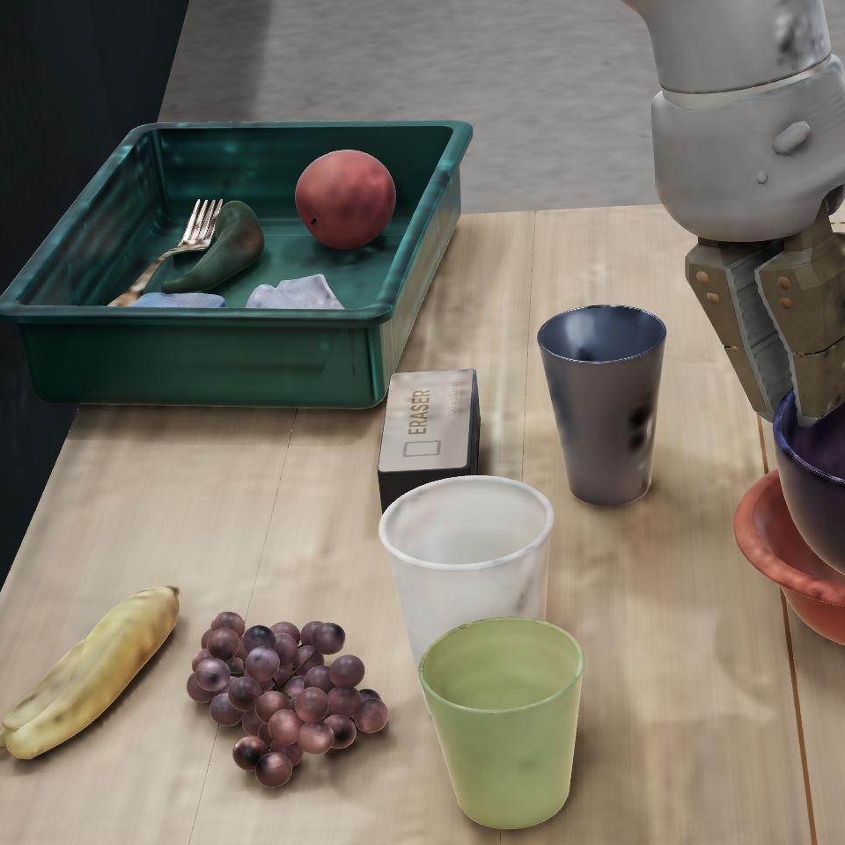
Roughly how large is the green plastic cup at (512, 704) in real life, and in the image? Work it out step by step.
Real size: about 10.0 cm
Edge pixels: (486, 618), (548, 818)
Size in the image = sqrt((548 - 486)^2 + (818 - 618)^2) = 209 px
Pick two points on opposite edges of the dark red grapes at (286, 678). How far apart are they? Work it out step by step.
Real size: about 7.7 cm
Edge pixels: (214, 719), (343, 646)
Size in the image = sqrt((343 - 214)^2 + (719 - 646)^2) = 148 px
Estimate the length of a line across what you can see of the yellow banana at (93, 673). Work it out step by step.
Real size: about 3.6 cm
Edge pixels: (70, 649), (117, 697)
Size in the image = sqrt((117 - 70)^2 + (697 - 649)^2) = 67 px
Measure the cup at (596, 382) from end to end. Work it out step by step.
Real size: about 11.8 cm
Edge pixels: (584, 502), (604, 304)
Size in the image = sqrt((604 - 584)^2 + (502 - 304)^2) = 199 px
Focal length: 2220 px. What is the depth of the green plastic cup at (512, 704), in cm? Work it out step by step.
Distance from the camera = focal length * real size / size in the image = 2220 * 10.0 / 209 = 106.2 cm
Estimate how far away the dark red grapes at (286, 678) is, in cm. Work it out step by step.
Distance from the camera = focal length * real size / size in the image = 2220 * 7.7 / 148 = 115.5 cm
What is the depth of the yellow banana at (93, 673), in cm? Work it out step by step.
Distance from the camera = focal length * real size / size in the image = 2220 * 3.6 / 67 = 119.3 cm
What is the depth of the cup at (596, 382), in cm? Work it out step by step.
Distance from the camera = focal length * real size / size in the image = 2220 * 11.8 / 199 = 131.6 cm
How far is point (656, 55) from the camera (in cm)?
101.5
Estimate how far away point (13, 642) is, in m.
1.221
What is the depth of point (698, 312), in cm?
153.1
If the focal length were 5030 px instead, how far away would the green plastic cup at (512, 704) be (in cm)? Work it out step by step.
Distance from the camera = focal length * real size / size in the image = 5030 * 10.0 / 209 = 240.7 cm
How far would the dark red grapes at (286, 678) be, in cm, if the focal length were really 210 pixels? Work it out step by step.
Distance from the camera = focal length * real size / size in the image = 210 * 7.7 / 148 = 10.9 cm
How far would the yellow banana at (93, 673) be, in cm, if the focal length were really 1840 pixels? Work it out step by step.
Distance from the camera = focal length * real size / size in the image = 1840 * 3.6 / 67 = 98.9 cm
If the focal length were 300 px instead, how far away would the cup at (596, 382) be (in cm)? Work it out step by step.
Distance from the camera = focal length * real size / size in the image = 300 * 11.8 / 199 = 17.8 cm
